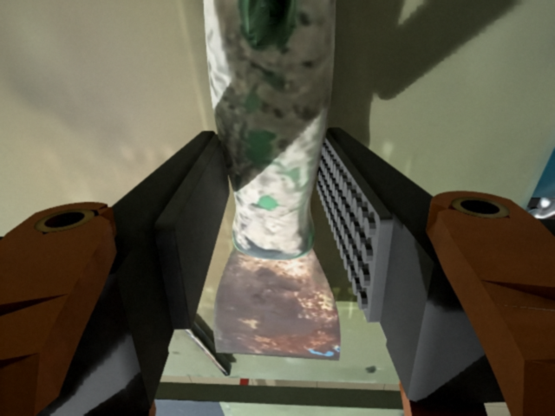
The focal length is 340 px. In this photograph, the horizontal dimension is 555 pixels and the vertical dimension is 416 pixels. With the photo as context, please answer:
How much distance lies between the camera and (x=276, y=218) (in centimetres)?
11.3

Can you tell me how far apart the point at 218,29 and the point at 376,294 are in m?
0.064

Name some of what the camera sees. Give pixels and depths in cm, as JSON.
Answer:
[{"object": "thin metal strip", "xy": [220, 361], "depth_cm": 25.5}, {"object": "rusty scraper", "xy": [252, 121], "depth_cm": 8.7}]

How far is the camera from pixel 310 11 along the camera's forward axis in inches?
2.80

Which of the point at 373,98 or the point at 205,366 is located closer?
the point at 373,98

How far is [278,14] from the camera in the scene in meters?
0.079

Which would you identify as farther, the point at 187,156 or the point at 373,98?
the point at 373,98

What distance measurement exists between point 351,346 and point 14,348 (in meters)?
0.250

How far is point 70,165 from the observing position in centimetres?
16.7

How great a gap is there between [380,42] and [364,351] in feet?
0.677

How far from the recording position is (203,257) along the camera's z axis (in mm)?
69

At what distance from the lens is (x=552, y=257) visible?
3.0 centimetres

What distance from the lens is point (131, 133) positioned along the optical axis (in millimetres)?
153

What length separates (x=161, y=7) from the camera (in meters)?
0.122

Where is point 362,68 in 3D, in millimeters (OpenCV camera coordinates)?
(32, -53, 129)

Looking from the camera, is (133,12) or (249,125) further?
(133,12)

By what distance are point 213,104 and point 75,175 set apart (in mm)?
116

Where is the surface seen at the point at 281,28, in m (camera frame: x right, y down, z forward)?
(0.001, -0.041, 0.078)
